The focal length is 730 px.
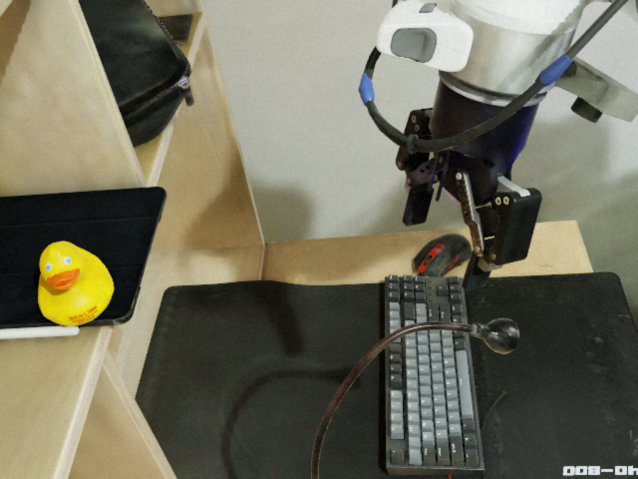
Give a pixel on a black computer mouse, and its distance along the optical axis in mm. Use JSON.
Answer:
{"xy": [457, 249], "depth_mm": 1271}

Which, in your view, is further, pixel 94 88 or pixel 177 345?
pixel 177 345

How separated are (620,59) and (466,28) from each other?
1141 millimetres

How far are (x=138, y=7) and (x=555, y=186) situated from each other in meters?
1.17

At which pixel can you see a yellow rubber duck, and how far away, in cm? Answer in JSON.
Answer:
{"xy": [74, 285], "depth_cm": 59.6}

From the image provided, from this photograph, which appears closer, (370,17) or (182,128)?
(182,128)

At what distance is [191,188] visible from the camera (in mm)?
1267

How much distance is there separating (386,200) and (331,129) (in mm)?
243

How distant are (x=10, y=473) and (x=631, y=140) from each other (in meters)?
1.47

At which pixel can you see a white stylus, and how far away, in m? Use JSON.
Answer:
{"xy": [65, 328], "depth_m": 0.615}

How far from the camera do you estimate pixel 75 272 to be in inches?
22.98

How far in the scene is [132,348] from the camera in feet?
4.00

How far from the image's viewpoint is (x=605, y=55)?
146.7 centimetres

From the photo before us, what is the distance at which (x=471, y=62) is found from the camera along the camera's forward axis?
48.9 centimetres

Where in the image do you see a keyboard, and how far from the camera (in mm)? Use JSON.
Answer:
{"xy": [441, 402], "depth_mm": 1050}

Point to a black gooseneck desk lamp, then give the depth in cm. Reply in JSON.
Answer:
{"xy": [504, 329], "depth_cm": 65.6}

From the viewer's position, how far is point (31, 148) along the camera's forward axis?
2.339ft

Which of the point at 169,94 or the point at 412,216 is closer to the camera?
the point at 412,216

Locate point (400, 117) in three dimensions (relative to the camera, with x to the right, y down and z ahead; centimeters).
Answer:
(17.7, -26.5, 158.1)

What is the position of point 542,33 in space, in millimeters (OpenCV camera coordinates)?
(143, -132, 467)

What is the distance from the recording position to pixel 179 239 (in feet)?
4.45

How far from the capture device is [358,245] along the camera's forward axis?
1.35 meters
